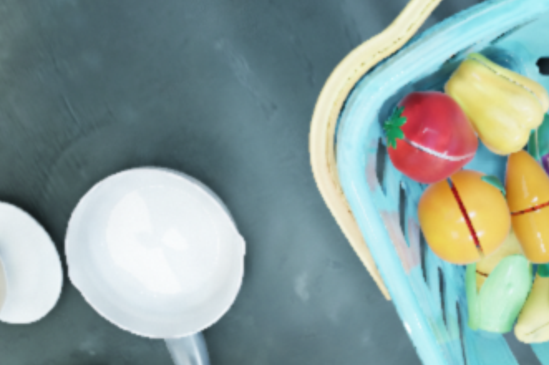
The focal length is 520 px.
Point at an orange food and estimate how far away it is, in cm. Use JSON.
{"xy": [440, 238], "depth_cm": 29.6}
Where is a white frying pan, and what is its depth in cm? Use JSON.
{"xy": [160, 281], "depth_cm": 36.0}
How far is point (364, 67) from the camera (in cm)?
19.4
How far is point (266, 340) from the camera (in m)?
0.38
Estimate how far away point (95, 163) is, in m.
0.34
